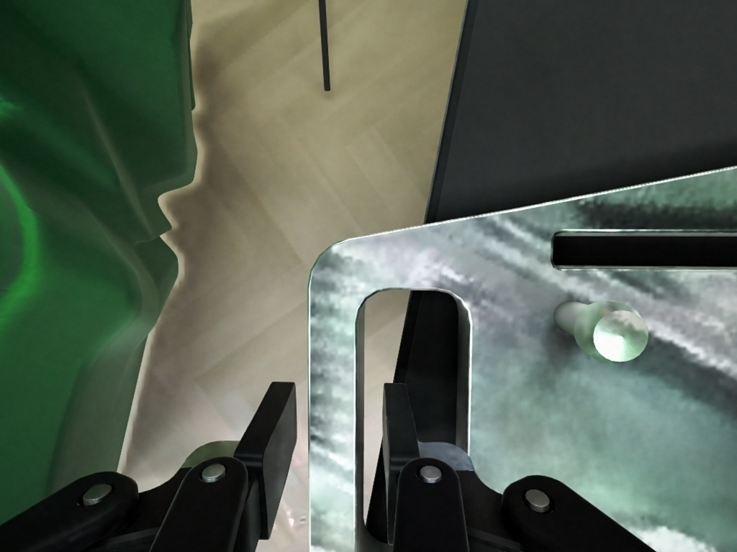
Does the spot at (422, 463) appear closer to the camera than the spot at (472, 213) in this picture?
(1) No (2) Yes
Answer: 2
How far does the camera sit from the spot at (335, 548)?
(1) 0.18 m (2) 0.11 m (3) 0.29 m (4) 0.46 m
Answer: 2
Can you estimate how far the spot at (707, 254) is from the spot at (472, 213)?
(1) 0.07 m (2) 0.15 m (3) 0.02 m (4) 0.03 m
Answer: 1
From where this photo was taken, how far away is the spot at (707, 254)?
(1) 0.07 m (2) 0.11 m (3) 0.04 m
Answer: 2
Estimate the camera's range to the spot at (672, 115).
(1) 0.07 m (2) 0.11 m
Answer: 2
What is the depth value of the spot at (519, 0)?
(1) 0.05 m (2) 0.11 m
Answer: 2
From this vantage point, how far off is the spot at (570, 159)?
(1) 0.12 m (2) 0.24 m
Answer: 1
